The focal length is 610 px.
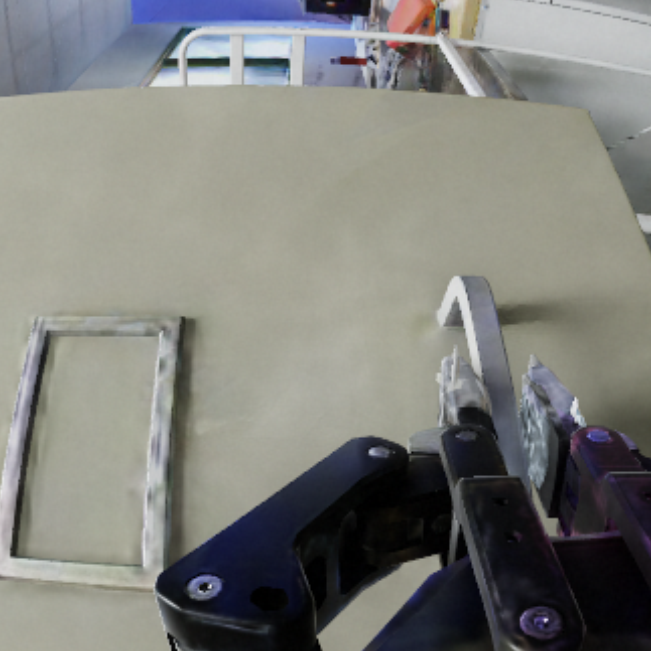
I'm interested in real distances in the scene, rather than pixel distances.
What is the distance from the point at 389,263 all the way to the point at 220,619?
0.16 m

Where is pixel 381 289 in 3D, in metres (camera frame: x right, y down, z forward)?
(0.019, -0.013, 0.210)

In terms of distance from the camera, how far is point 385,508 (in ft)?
0.36

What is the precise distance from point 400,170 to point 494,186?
0.04 m

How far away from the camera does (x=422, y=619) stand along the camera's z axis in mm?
78

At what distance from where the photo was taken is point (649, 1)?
103.5 centimetres

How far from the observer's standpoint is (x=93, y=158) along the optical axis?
24.0 cm

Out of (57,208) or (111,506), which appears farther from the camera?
(57,208)

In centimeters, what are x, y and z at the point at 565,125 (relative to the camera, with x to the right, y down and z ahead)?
(11.5, -9.7, 27.0)

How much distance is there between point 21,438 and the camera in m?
0.17

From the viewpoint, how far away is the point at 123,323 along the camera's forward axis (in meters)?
0.20

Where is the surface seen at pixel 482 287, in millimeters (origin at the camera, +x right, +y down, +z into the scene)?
(46, -11, 175)

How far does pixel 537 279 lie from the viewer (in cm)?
21.7

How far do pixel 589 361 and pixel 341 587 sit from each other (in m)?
0.13

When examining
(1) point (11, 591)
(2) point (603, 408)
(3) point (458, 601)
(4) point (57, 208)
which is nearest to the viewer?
(3) point (458, 601)

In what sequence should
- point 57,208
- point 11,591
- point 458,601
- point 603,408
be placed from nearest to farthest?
1. point 458,601
2. point 11,591
3. point 603,408
4. point 57,208

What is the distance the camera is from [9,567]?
0.15 m

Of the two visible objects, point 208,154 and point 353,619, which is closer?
point 353,619

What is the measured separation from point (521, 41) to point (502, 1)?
0.287 feet

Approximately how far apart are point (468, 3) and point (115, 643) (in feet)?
3.45

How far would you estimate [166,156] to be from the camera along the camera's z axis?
242 millimetres

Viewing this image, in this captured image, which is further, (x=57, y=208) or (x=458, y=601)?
(x=57, y=208)

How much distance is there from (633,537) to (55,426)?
6.36 inches
